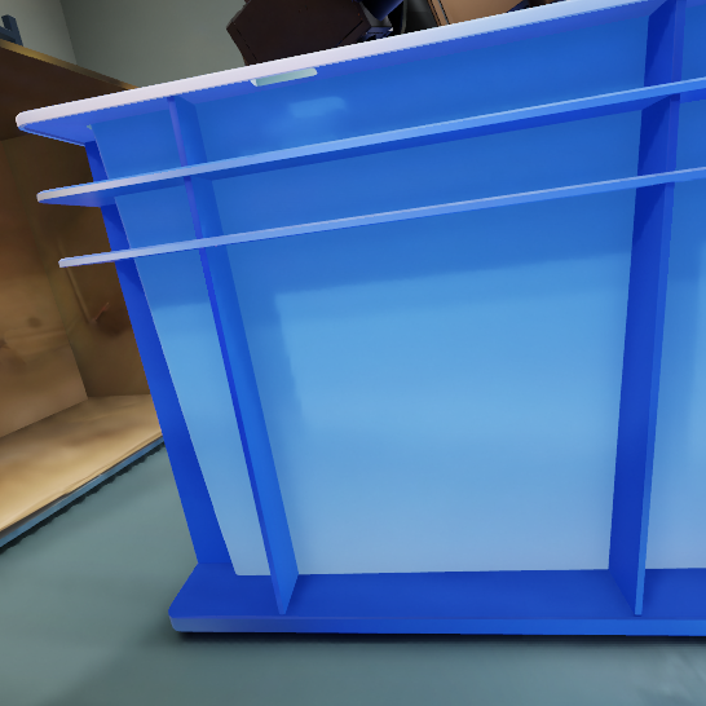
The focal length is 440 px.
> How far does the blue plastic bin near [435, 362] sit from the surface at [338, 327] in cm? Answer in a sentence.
It comes to 4.0 cm.
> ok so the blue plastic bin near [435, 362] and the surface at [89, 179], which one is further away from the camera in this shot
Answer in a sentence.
That's the surface at [89, 179].
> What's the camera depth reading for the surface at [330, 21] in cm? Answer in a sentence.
The camera is 20.8 cm from the surface at [330, 21].
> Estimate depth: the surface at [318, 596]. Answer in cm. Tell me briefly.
Somewhere near 19.4 cm.
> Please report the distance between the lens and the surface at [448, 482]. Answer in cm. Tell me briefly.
18.4 cm from the camera.
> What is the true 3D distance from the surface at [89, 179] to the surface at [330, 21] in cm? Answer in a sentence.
I'd say 42.1 cm.
